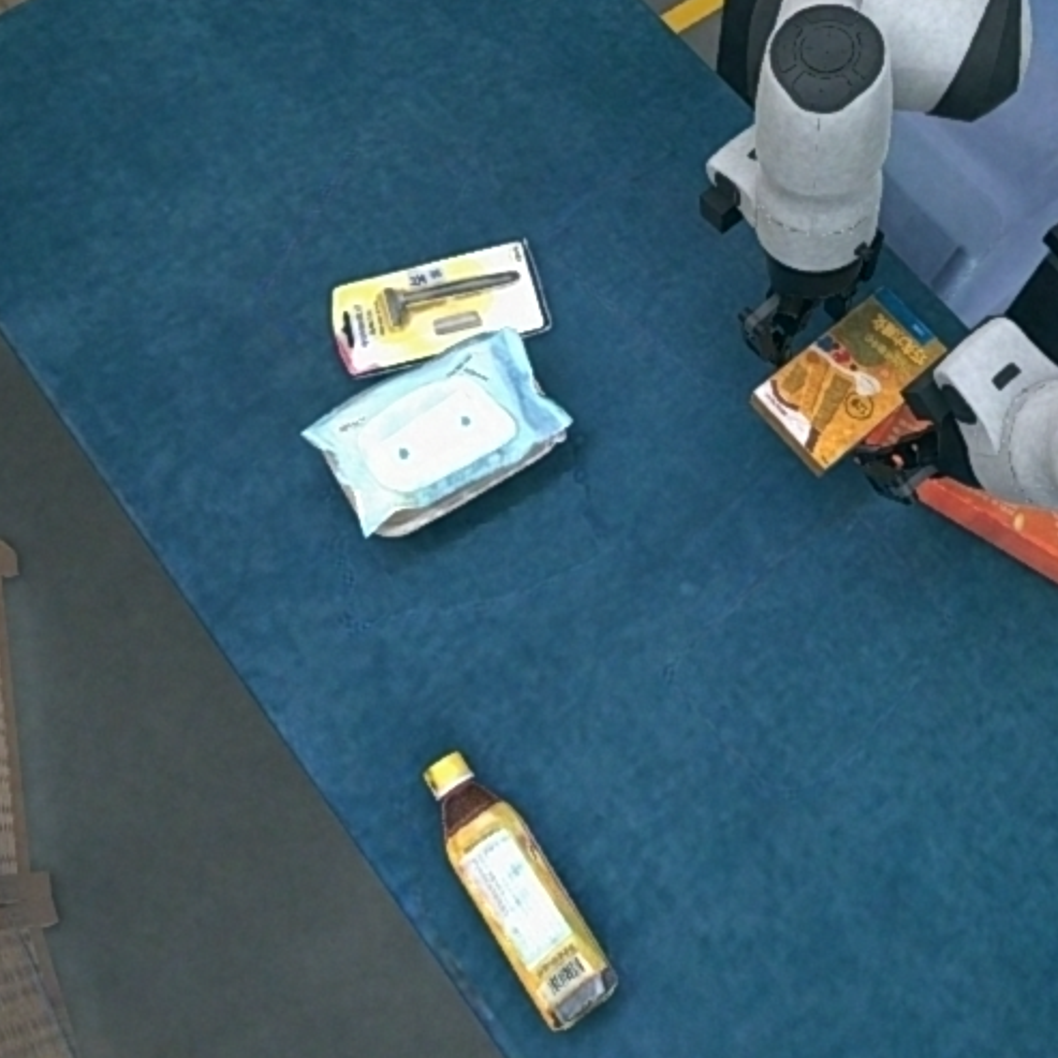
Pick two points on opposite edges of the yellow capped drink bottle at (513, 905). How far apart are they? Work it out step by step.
Physical size ≈ 5.9 cm
Edge pixels: (487, 921), (557, 879)
Apparent size = sqrt((557 - 487)^2 + (921 - 879)^2) = 82 px
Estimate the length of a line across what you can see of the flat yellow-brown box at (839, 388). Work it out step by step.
Physical size ≈ 15.4 cm
Edge pixels: (783, 437), (918, 321)
Apparent size = sqrt((918 - 783)^2 + (437 - 321)^2) = 178 px
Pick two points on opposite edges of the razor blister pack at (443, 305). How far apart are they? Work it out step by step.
Physical size ≈ 18.9 cm
Edge pixels: (335, 333), (531, 283)
Apparent size = sqrt((531 - 335)^2 + (333 - 283)^2) = 202 px
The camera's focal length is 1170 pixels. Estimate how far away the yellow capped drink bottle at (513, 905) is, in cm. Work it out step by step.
Distance from the camera = focal length * physical size / apparent size = 1170 * 5.9 / 82 = 84.2 cm
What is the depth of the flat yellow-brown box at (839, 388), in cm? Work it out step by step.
Distance from the camera = focal length * physical size / apparent size = 1170 * 15.4 / 178 = 101.2 cm
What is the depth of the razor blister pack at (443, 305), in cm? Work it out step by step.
Distance from the camera = focal length * physical size / apparent size = 1170 * 18.9 / 202 = 109.5 cm
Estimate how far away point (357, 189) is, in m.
1.155
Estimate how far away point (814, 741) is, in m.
0.979
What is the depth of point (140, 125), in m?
1.176
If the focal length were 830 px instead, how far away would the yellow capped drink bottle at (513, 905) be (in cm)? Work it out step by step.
Distance from the camera = focal length * physical size / apparent size = 830 * 5.9 / 82 = 59.7 cm
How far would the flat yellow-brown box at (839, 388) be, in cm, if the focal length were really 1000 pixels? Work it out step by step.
Distance from the camera = focal length * physical size / apparent size = 1000 * 15.4 / 178 = 86.5 cm
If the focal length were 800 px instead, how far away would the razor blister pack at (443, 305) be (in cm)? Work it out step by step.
Distance from the camera = focal length * physical size / apparent size = 800 * 18.9 / 202 = 74.9 cm
